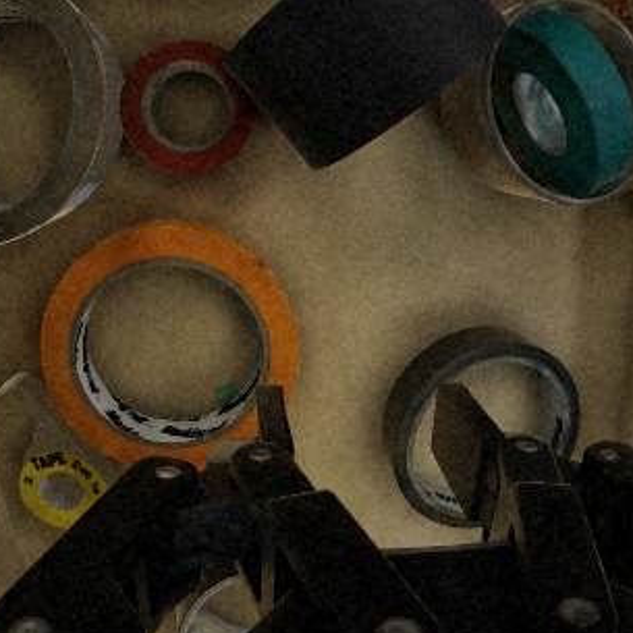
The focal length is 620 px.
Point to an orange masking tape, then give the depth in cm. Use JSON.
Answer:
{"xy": [237, 270], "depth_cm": 23.5}

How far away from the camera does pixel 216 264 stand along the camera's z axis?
233 millimetres

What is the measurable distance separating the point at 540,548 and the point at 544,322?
0.715 feet

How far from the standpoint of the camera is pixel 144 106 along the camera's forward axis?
21.8 centimetres

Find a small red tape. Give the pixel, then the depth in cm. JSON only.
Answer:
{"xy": [144, 129], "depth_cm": 22.0}

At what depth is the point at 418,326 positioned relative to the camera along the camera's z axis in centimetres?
27.9

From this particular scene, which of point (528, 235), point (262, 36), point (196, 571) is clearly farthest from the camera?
point (528, 235)

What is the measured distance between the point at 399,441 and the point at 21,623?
21.0 cm

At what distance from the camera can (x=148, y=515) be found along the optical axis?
9.8 cm

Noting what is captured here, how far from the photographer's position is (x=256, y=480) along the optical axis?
0.110 metres

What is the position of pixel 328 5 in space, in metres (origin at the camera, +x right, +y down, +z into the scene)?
(0.005, -0.086, 0.157)

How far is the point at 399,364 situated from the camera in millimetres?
282

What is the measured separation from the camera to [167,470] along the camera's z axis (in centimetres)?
11.3

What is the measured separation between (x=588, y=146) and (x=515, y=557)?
15.8cm

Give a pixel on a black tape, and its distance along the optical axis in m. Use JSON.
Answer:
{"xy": [328, 46], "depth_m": 0.163}

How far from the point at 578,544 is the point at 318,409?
0.201 metres

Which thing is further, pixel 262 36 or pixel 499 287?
pixel 499 287

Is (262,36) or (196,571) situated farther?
(262,36)

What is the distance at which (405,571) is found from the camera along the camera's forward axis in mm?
91

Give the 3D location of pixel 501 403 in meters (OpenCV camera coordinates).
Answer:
(0.092, 0.042, 0.296)
